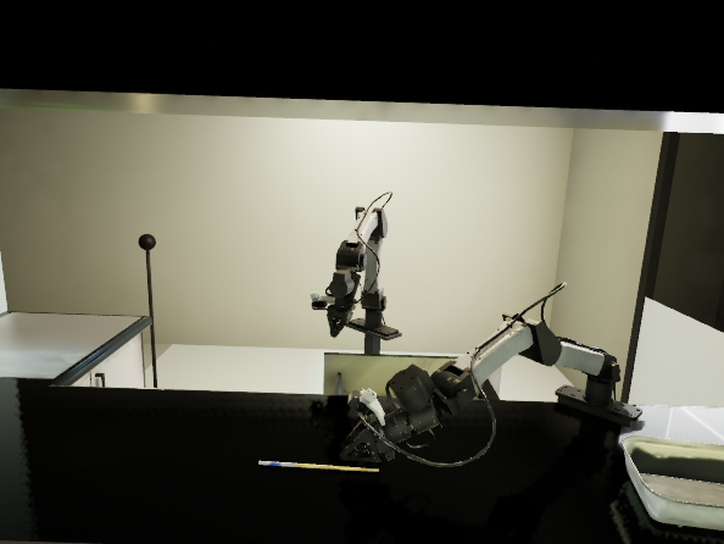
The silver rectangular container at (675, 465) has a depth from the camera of 102 cm.
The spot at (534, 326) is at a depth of 105 cm.
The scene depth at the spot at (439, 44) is 65 cm.
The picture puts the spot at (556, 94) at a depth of 66 cm.
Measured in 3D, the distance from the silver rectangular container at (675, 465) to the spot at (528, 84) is 84 cm.
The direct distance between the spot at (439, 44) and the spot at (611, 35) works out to 22 cm.
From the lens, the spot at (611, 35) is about 65 cm away.
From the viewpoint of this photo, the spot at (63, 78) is 65 cm away.
